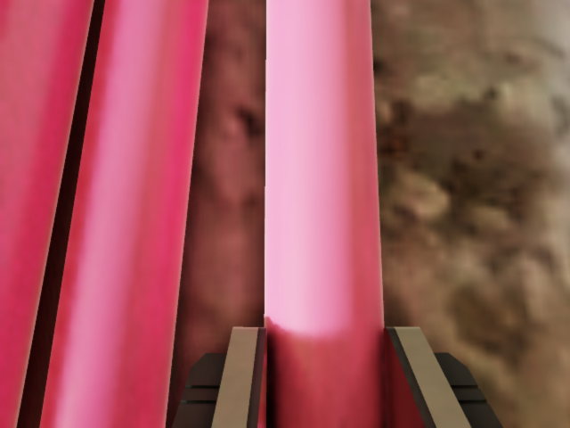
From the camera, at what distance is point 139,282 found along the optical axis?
106mm

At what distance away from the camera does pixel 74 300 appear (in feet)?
0.343

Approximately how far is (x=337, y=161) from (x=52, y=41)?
71 mm

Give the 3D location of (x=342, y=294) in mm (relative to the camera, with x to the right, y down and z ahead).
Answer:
(11, 15, 99)

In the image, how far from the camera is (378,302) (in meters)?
0.104

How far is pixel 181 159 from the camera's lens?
11.7 centimetres

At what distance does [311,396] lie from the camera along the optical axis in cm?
9.5

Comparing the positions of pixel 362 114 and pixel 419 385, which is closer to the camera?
pixel 419 385

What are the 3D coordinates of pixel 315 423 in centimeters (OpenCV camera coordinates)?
(0.5, 3.7, 9.4)

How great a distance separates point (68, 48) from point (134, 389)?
0.256 feet

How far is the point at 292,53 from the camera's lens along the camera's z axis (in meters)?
0.112

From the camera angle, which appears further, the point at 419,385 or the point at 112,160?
the point at 112,160

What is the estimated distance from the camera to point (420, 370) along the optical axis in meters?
0.089

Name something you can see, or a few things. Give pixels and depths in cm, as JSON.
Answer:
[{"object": "pink tube", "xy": [143, 55], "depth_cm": 11.6}]

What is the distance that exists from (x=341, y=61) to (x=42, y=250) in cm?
7.6

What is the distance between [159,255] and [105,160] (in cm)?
2.3

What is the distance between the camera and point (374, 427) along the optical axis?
0.097 metres
